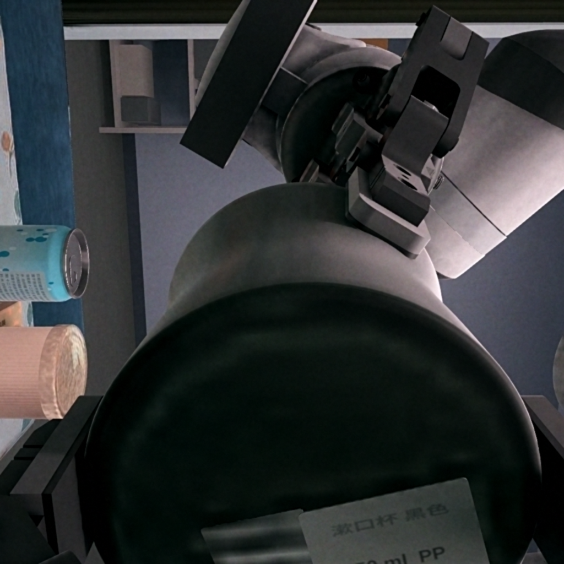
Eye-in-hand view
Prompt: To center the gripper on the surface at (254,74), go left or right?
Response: left

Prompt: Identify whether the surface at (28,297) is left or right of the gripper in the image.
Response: left

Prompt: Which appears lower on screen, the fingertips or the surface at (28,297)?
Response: the fingertips

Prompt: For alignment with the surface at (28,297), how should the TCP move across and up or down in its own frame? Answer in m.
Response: left: 0.186 m, then down: 0.060 m

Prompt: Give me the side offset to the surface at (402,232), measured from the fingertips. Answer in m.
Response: right: 0.024 m

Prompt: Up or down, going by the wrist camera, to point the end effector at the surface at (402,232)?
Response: up

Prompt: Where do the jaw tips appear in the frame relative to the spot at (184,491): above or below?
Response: above

